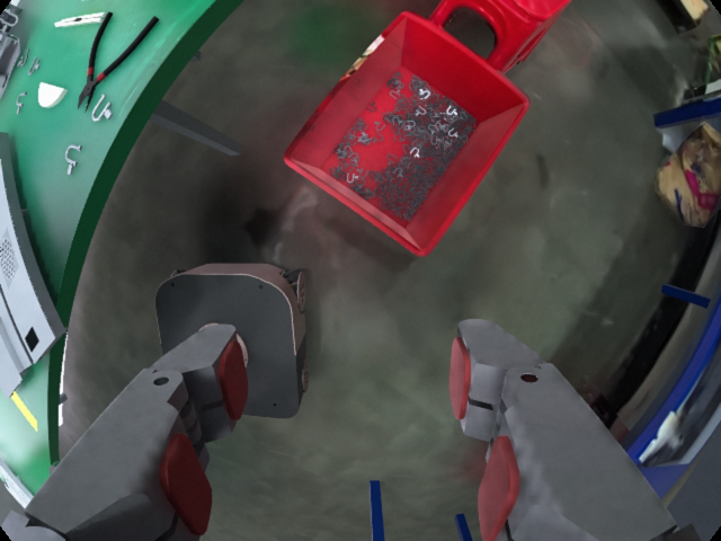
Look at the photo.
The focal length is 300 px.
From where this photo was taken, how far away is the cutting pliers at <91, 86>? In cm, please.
22.6 centimetres
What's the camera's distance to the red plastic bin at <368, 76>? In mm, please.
792 millimetres
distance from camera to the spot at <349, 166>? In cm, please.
100.4 centimetres
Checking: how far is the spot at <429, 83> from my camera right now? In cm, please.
94.5 centimetres
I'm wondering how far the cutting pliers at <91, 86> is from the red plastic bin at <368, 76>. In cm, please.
76.2 centimetres
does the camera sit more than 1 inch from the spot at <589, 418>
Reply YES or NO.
YES
